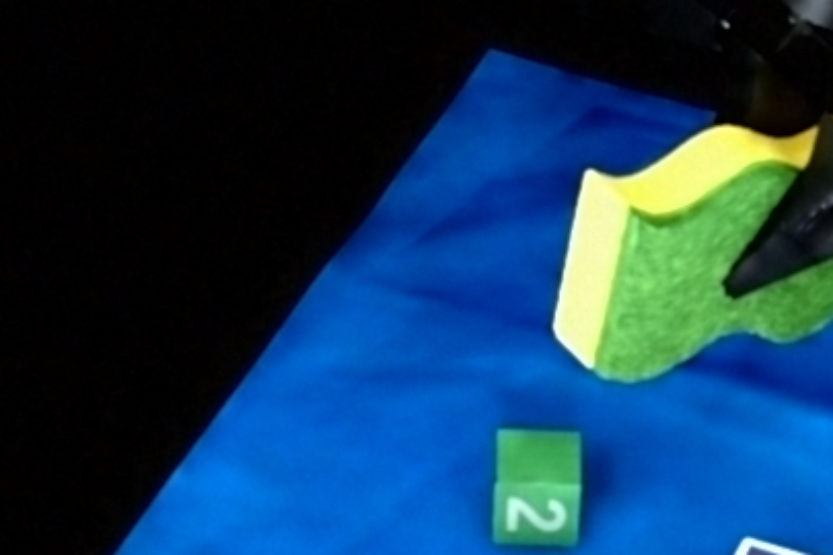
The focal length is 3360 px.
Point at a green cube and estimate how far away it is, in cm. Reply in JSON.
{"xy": [523, 516], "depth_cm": 119.5}
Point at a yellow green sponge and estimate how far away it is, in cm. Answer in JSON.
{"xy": [613, 317], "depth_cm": 108.0}
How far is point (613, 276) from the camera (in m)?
1.077
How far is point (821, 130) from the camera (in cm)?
107.6
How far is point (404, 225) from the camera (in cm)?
134.8
